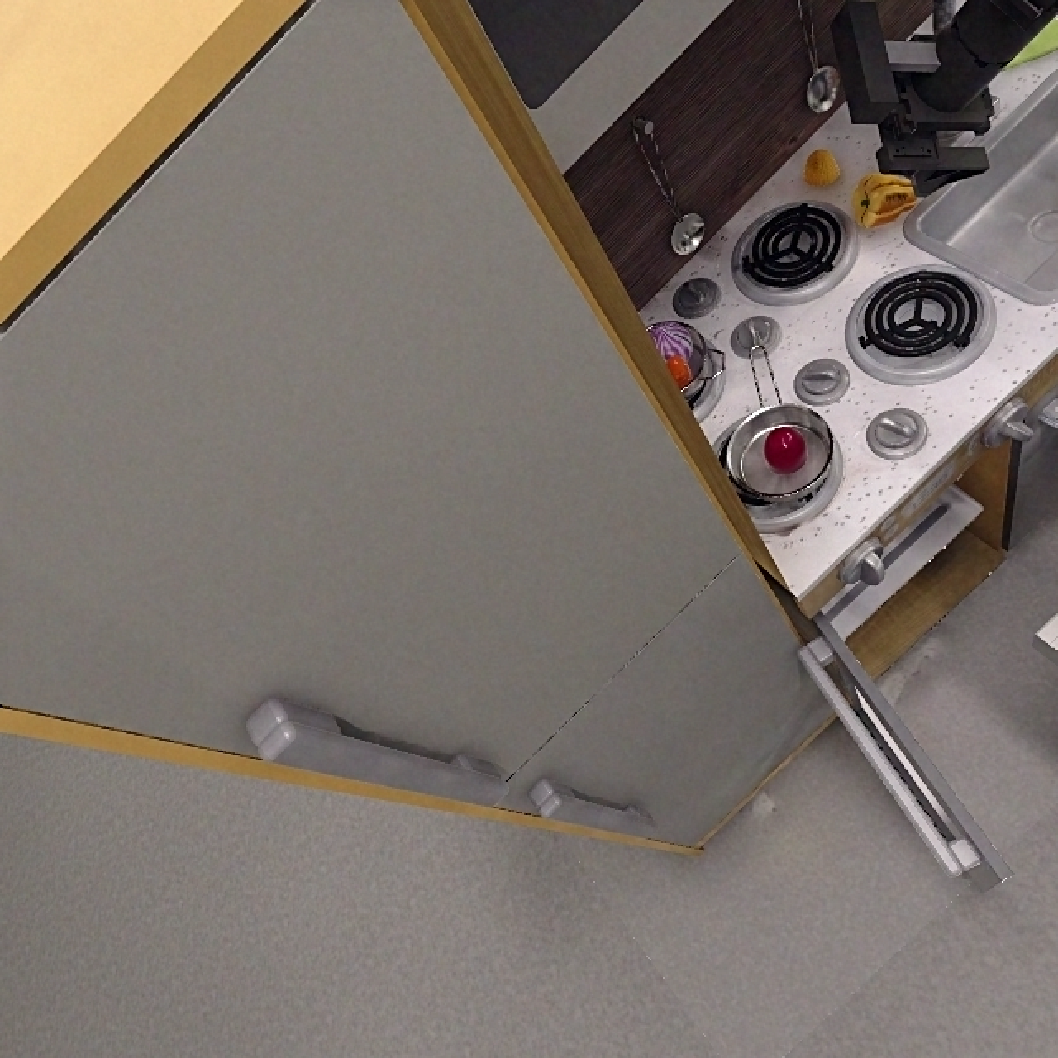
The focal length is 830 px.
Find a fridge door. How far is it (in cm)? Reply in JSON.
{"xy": [719, 738], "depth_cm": 92.5}
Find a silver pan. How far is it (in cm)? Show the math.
Pixel: (748, 445)
Opposite edges: (745, 419), (833, 439)
Span in the image = √((833 - 745)² + (439 - 419)²) = 90 px
Actual span ≈ 8.5 cm
Depth = focal length · actual span / span in the image = 830 · 8.5 / 90 = 78.4 cm
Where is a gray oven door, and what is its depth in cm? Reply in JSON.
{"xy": [964, 837], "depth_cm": 75.5}
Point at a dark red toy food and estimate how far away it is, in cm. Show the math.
Pixel: (777, 447)
Opposite edges: (786, 426), (786, 474)
Span in the image = 474 - 426 = 48 px
Actual span ≈ 4.7 cm
Depth = focal length · actual span / span in the image = 830 · 4.7 / 48 = 81.3 cm
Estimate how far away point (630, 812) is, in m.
0.87
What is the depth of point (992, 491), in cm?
104.6
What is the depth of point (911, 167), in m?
0.70
